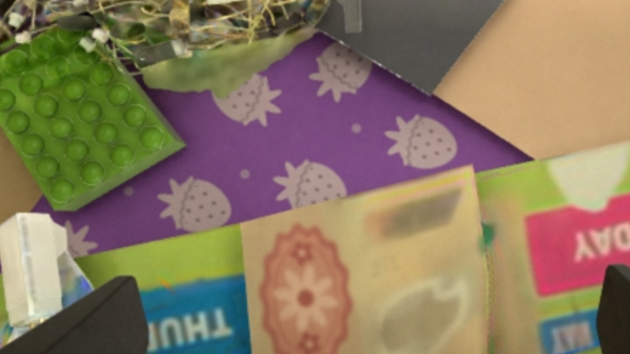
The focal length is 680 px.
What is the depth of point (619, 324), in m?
0.107
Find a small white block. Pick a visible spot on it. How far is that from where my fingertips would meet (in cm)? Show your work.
Where the fingertips would meet: at (371, 298), depth ≈ 11.6 cm
Small white block: at (30, 296), depth ≈ 15.8 cm
Ahead = object depth - fingertip depth = 15.8 - 11.6 = 4.2 cm
Right of the fingertips ≈ -7.9 cm
Down from the fingertips ≈ 0.8 cm
Total distance = √(ahead² + right² + down²) = √(4.2² + (-7.9)² + 0.8²) = 9.0 cm
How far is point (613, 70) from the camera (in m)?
0.454
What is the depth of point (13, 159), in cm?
44.9
